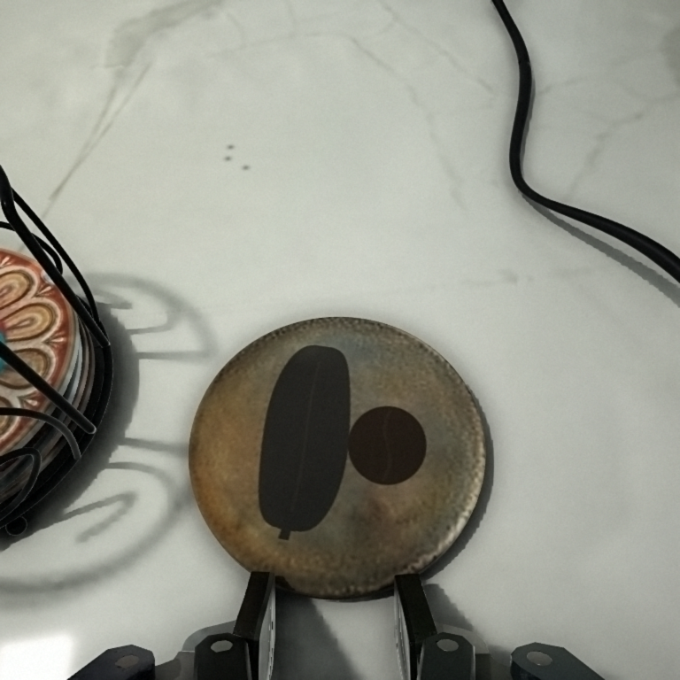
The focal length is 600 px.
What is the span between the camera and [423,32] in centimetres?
35.5

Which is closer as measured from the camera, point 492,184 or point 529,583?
point 529,583

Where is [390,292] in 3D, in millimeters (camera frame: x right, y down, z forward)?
(21, -20, 249)

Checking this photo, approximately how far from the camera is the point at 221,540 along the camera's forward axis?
186 millimetres

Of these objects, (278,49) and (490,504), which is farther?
(278,49)

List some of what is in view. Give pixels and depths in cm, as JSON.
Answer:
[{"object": "black wire basket", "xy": [16, 363], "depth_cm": 16.2}, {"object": "black power cable", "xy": [638, 242], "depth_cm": 22.9}, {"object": "round coaster", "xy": [363, 408], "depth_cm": 21.0}]

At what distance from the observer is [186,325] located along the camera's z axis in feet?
0.794

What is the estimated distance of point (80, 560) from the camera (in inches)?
7.57

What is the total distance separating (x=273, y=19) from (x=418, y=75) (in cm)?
10.3

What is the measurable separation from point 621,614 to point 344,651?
0.084 m

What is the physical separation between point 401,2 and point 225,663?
1.241ft

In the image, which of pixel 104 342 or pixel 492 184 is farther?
pixel 492 184

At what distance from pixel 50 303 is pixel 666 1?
0.393m

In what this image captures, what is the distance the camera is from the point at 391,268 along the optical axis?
256 mm

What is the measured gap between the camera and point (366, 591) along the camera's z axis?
0.583 feet

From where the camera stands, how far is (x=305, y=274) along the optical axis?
25.5 cm

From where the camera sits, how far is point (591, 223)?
0.797 feet

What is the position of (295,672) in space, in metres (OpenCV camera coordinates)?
(-0.013, 0.097, 0.174)
